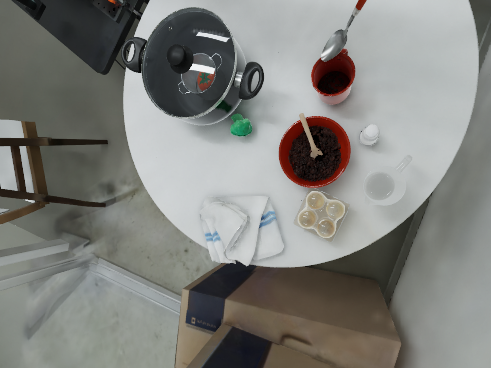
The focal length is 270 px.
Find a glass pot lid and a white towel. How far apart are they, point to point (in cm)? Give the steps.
Glass pot lid: at (204, 64), depth ≈ 58.3 cm
White towel: at (248, 222), depth ≈ 69.8 cm
Offset in the image plane ≈ 36.7 cm
Depth offset = 69.8 - 58.3 = 11.5 cm
Straight-line distance = √(offset in the image plane² + depth offset²) = √(36.7² + 11.5²) = 38.5 cm
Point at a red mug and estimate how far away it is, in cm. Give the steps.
Pixel: (337, 63)
Opposite edges: (314, 87), (354, 69)
Apparent span = √((354 - 314)² + (87 - 69)²) = 44 px
Real span ≈ 8.7 cm
Depth = focal length × real span / apparent span = 270 × 8.7 / 44 = 53.4 cm
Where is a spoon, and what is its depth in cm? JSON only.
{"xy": [337, 39], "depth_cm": 53.6}
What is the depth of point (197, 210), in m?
0.76
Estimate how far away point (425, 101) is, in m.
0.58
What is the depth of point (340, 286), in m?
1.21
